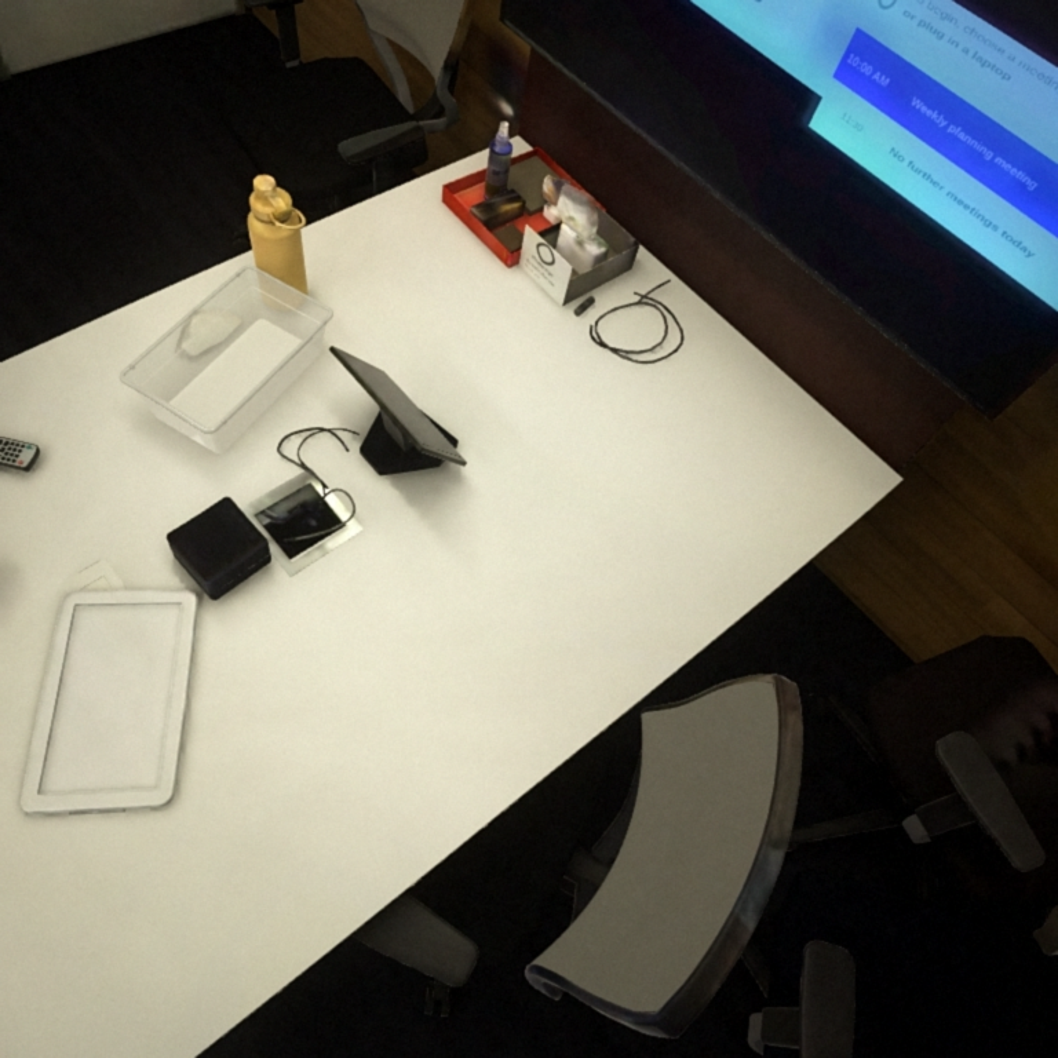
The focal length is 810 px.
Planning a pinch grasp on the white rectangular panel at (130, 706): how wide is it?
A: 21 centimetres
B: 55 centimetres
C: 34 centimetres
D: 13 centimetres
A
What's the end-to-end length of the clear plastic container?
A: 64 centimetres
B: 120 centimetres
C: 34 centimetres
C
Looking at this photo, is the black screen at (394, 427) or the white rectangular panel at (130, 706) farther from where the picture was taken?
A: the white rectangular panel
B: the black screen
B
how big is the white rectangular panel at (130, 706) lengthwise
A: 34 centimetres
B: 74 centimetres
A
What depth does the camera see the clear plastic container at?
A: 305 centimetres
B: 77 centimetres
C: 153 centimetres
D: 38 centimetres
C
